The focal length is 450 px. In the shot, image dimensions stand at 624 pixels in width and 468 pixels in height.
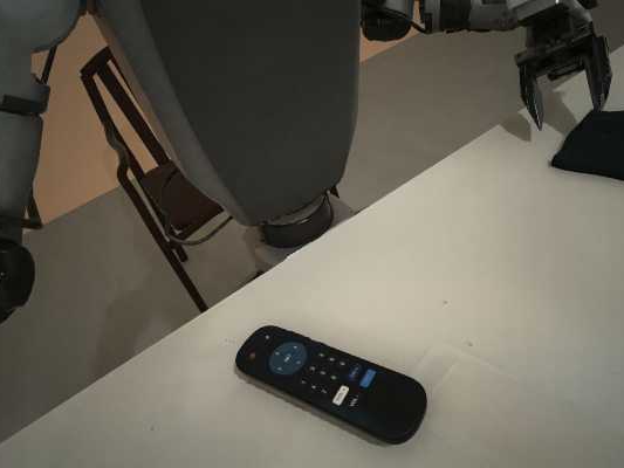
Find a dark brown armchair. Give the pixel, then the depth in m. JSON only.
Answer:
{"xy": [118, 93], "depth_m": 1.467}

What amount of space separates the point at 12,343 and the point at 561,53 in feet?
6.576

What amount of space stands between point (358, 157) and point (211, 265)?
0.844 m

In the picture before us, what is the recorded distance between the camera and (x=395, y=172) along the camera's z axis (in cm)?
192.9

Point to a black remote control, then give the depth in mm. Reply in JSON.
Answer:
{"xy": [350, 396], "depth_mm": 278}

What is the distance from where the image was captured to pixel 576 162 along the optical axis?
0.405 meters

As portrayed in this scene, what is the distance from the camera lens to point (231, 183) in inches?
15.92

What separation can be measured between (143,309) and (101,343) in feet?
0.578

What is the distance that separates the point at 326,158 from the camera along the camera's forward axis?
0.445 m

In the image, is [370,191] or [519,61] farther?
[370,191]

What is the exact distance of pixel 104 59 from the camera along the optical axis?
142.1cm

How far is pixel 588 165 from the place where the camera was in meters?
0.398

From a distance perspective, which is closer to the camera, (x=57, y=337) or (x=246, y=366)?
(x=246, y=366)

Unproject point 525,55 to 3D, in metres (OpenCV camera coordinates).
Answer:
(0.222, -0.186, 0.462)

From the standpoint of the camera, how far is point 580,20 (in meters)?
0.435

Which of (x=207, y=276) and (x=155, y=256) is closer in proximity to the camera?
(x=207, y=276)

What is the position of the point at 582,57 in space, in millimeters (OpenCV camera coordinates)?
(278, -181, 454)

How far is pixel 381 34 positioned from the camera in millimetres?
557

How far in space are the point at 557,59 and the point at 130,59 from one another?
0.410 meters
